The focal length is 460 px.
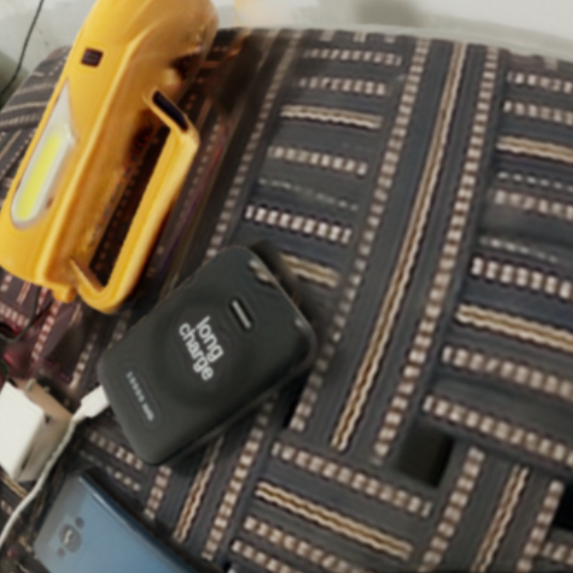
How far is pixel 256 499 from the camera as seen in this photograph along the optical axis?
0.684ft

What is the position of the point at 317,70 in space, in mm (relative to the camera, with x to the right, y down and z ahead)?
(22, -129, 257)

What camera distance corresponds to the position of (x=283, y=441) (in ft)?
0.696

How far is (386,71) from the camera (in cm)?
24.0

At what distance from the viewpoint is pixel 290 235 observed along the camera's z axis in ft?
0.779

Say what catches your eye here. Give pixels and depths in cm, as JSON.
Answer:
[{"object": "blue phone case", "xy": [100, 572], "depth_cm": 21.1}, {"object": "black power bank", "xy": [201, 374], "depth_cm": 21.8}, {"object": "yellow torch", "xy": [113, 56], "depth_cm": 22.3}]

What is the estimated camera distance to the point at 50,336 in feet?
0.896

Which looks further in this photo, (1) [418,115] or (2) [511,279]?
(1) [418,115]

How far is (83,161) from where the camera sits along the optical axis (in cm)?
23.1

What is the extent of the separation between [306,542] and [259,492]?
34 mm

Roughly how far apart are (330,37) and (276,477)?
25.5 centimetres

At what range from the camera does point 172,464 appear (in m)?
0.228

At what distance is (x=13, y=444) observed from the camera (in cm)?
22.8

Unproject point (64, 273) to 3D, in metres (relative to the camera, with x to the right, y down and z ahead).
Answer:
(-0.129, -0.007, 0.247)

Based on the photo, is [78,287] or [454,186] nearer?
[454,186]

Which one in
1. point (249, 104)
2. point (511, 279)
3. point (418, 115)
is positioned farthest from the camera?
point (249, 104)

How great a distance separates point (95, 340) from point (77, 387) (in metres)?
0.032
